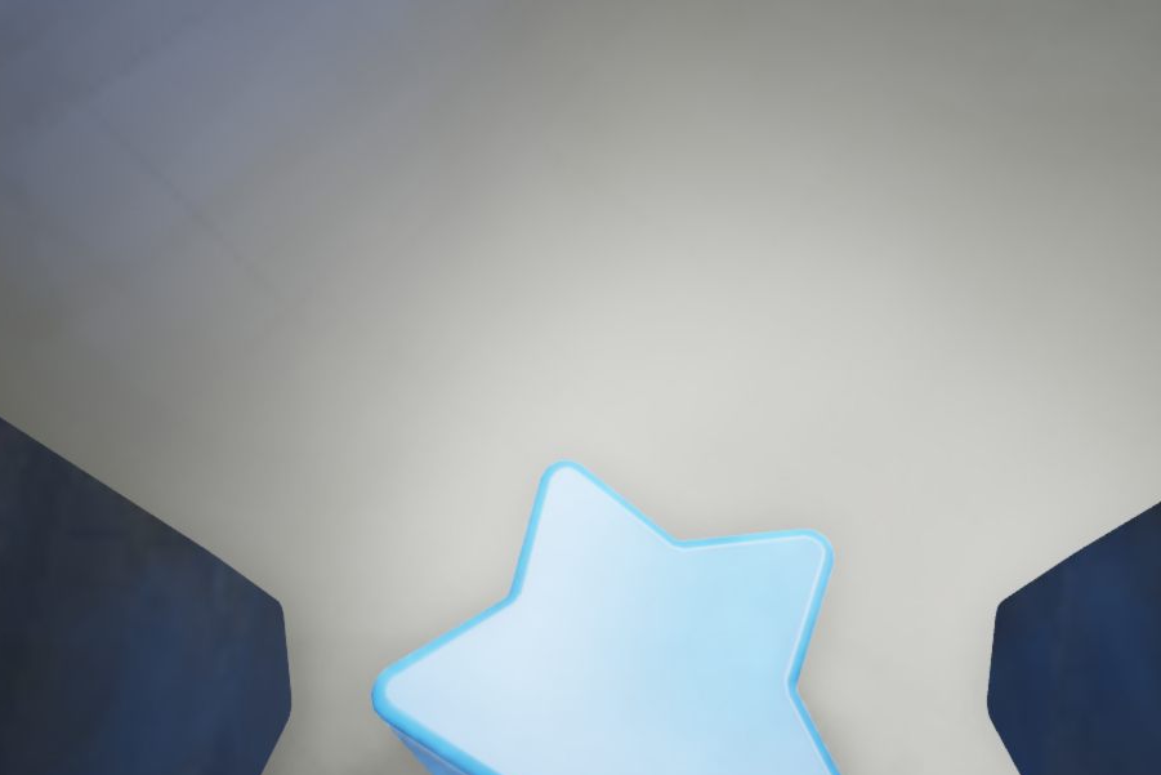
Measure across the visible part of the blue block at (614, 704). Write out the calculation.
True size ≈ 3.7 cm
Endpoints: (431, 774), (814, 628)
Size in the image = sqrt((814 - 431)^2 + (774 - 628)^2) = 410 px
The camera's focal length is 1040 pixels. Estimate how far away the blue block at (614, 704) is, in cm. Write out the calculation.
Depth = focal length * true size / size in the image = 1040 * 3.7 / 410 = 9.4 cm
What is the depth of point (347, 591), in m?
0.134
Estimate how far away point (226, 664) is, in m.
0.083
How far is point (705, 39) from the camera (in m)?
0.189
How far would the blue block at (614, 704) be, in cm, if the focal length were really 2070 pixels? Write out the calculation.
Depth = focal length * true size / size in the image = 2070 * 3.7 / 410 = 18.7 cm
